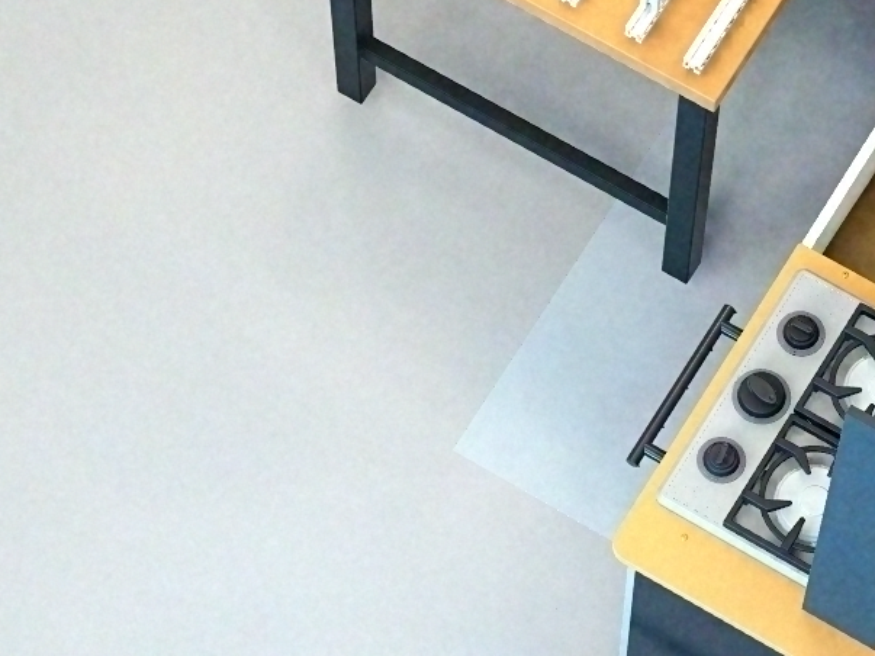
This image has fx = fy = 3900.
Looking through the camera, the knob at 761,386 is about 3.9 meters away.
